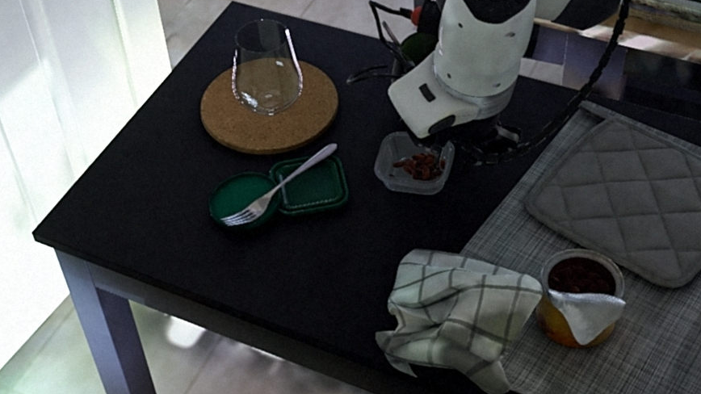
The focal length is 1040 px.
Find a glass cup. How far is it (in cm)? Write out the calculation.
Location: (263, 48)
Endpoints: (267, 19), (267, 115)
Span in the image = 115 - 19 = 96 px
Physical span ≈ 12.2 cm
Depth = focal length × physical span / span in the image = 1040 × 12.2 / 96 = 132.2 cm
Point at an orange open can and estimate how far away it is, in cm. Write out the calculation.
Location: (582, 316)
Endpoints: (575, 348), (589, 250)
Span in the image = √((589 - 575)² + (348 - 250)²) = 99 px
Physical span ≈ 10.5 cm
Depth = focal length × physical span / span in the image = 1040 × 10.5 / 99 = 110.3 cm
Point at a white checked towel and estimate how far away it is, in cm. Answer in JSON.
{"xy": [462, 318], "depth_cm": 105.9}
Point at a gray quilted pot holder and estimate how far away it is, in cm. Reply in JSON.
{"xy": [591, 199], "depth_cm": 122.9}
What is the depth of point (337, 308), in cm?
115.7
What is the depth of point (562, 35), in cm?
156.0
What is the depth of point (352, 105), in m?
1.389
